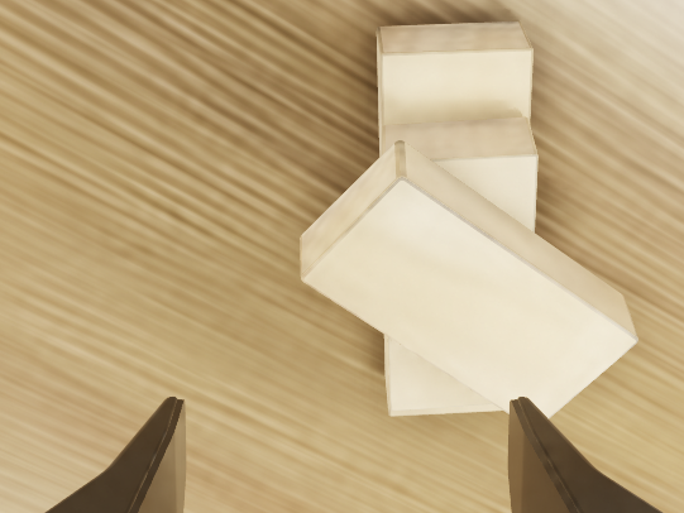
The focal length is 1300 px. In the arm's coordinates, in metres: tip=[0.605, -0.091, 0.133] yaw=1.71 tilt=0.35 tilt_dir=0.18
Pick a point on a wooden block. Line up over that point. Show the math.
Wooden block: at (455, 298)
Going straight down, the gripper lands at: (338, 250)
Gap right in the image ~ 0.022 m
Gap up in the image ~ -0.011 m
Image right, in the arm's axes = (cos(yaw), sin(yaw)) = (cos(1.71), sin(1.71)) = (-0.139, 0.990)
Image up, in the arm's axes = (-sin(yaw), cos(yaw)) = (-0.990, -0.139)
Move = gap right * image right + gap up * image up = 0.022 * (-0.139, 0.990) + (-0.011) * (-0.990, -0.139) = (0.008, 0.023) m
New position = tip + move = (0.605, -0.091) + (0.008, 0.023) = (0.613, -0.068) m
Length of the move = sqrt(0.008**2 + 0.023**2) = 0.024 m
Lined up already (within 0.02 m)? 0.024 >= 0.02, so no
